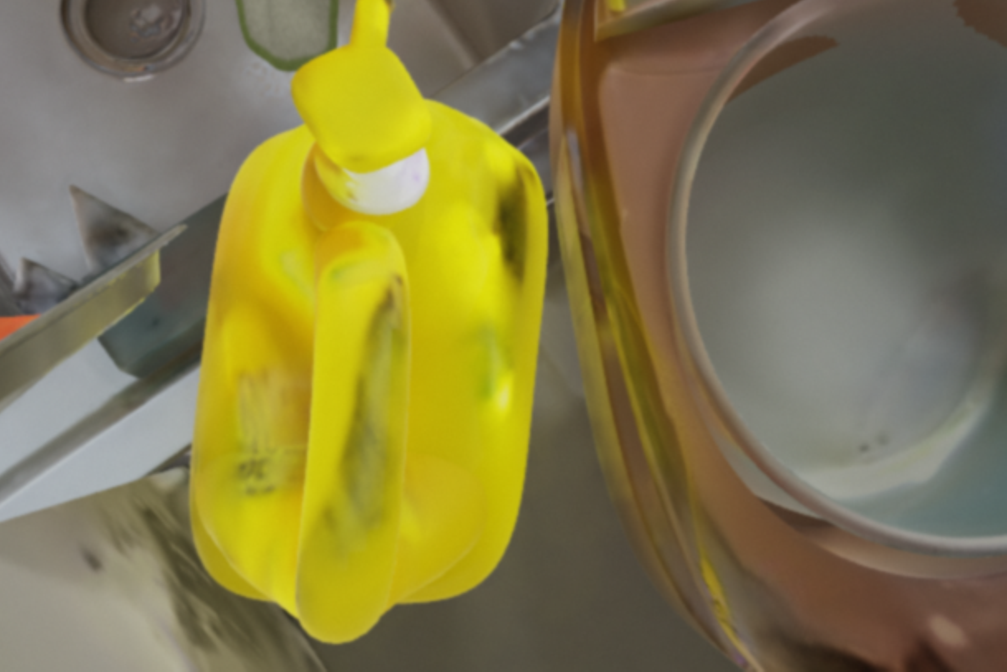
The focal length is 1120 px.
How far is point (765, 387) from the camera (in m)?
0.574
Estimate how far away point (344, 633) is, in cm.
31.0
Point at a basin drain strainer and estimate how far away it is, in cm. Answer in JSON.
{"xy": [147, 14], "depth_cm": 93.1}
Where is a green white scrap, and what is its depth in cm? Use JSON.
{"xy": [288, 0], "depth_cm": 87.3}
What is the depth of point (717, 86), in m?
0.438
